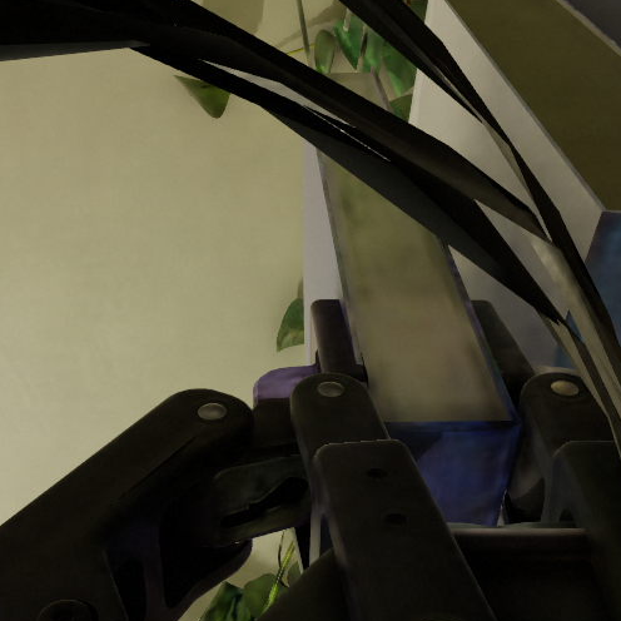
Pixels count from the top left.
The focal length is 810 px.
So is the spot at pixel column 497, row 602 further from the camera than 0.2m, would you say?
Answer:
no
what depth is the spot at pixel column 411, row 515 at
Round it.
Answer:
Relative to the camera, the spot at pixel column 411, row 515 sits at a depth of 0.09m.
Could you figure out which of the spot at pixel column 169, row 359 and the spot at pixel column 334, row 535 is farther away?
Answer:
Comparing the spot at pixel column 169, row 359 with the spot at pixel column 334, row 535, the object at greater depth is the spot at pixel column 169, row 359.
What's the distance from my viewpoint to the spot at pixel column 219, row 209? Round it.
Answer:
The spot at pixel column 219, row 209 has a depth from the camera of 0.62m.
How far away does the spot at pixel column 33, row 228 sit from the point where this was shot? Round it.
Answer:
The range from the camera to the spot at pixel column 33, row 228 is 0.62m.
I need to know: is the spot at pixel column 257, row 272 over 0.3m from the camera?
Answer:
yes
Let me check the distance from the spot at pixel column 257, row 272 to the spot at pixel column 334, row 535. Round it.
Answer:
The spot at pixel column 257, row 272 and the spot at pixel column 334, row 535 sit about 0.57m from each other.
